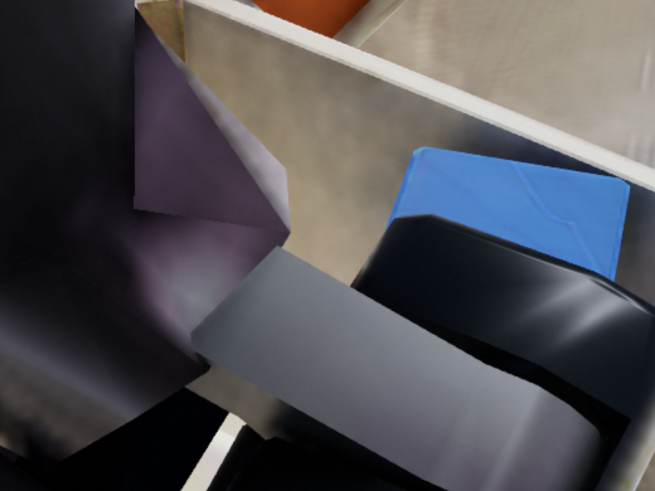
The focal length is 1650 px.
<question>Report the depth value at the surface at (387, 426). Give it in metres.</question>
<answer>0.105</answer>
<question>Depth reading at the surface at (436, 319) in metres?</question>
<answer>0.110</answer>
<question>At what distance from the camera does the surface at (444, 69) appear in metres?</question>
<answer>0.300</answer>
<question>Can you tell how far the surface at (413, 437) is from the camera in metres?</question>
<answer>0.105</answer>
<question>Please tell me the depth of the surface at (34, 61) as seen from the camera. Give it in metres.</question>
<answer>0.088</answer>
<question>distance from camera to the surface at (410, 390) in metres?</question>
<answer>0.106</answer>
